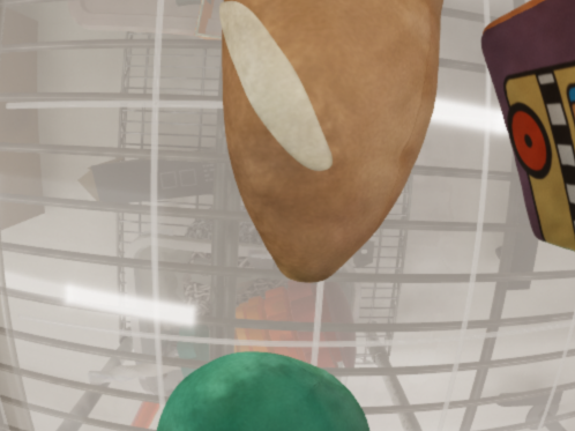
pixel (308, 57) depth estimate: 0.08 meters
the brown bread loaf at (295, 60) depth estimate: 0.08 meters
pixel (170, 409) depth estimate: 0.11 meters
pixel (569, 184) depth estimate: 0.11 meters
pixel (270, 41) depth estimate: 0.08 meters
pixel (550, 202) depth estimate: 0.12 meters
